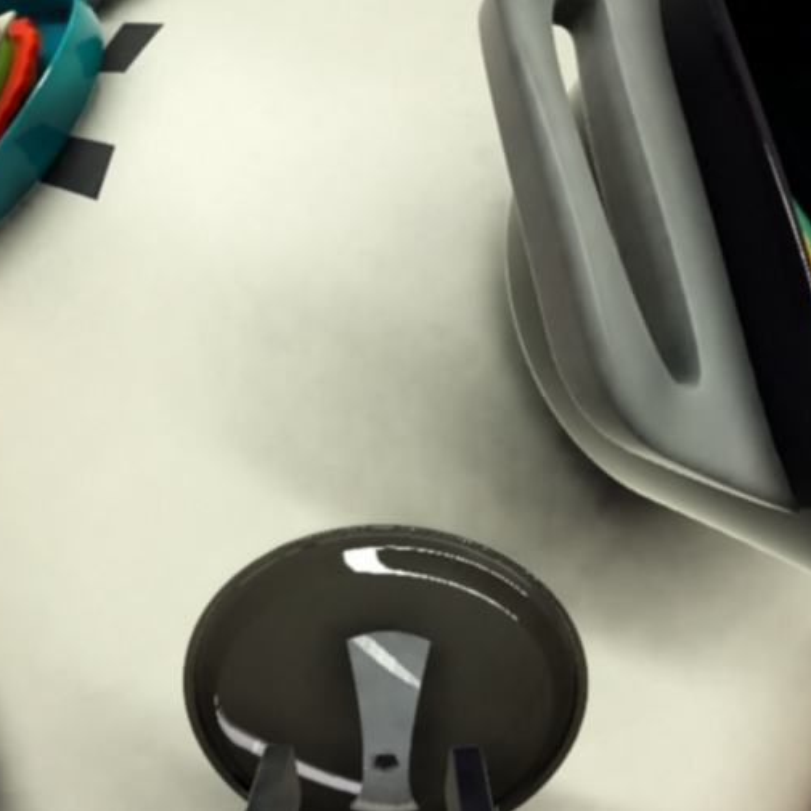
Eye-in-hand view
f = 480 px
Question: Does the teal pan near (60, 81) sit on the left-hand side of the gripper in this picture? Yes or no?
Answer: Yes

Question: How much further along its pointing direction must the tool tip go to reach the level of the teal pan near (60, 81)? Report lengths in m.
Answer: Approximately 0.015 metres.

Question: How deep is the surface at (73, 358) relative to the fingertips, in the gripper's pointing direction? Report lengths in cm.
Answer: Around 2.8 centimetres forward.

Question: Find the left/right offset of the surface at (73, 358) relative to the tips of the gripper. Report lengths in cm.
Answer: 8.3 centimetres left, more or less.

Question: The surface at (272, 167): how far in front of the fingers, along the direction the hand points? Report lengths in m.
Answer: 0.032 metres.

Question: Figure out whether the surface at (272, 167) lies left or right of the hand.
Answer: I'd say left.

